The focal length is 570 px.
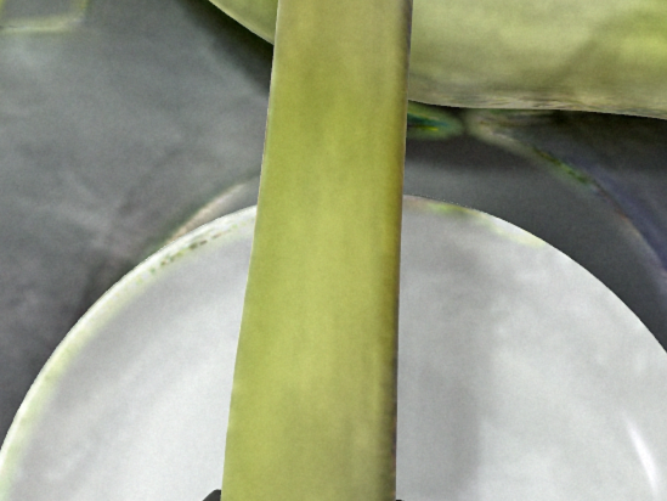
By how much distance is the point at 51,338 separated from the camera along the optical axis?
17.9 cm

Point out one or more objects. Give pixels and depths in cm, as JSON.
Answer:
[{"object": "long straight green gourd", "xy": [283, 449], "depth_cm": 8.5}, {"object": "long curved green gourd", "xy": [478, 31], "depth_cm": 16.7}]

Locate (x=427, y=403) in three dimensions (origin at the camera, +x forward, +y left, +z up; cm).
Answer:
(17.6, -2.9, -4.7)

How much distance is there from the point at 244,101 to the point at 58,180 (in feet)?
0.226

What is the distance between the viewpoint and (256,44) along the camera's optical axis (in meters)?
0.208

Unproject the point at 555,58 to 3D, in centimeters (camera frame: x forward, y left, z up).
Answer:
(17.3, -6.6, 5.7)

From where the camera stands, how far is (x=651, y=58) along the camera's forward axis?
0.174m

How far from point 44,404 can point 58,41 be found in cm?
12.9

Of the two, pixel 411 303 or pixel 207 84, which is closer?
pixel 411 303

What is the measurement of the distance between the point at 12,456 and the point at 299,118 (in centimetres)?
11.9

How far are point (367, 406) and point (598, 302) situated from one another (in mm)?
107

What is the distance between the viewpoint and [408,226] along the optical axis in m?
0.174

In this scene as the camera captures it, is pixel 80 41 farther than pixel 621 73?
Yes

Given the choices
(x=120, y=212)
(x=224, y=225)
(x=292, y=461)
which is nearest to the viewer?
(x=292, y=461)

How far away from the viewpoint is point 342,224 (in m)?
0.098

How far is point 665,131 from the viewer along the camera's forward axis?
20.9 centimetres

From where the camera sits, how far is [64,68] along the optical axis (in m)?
0.201

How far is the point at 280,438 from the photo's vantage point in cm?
8.6
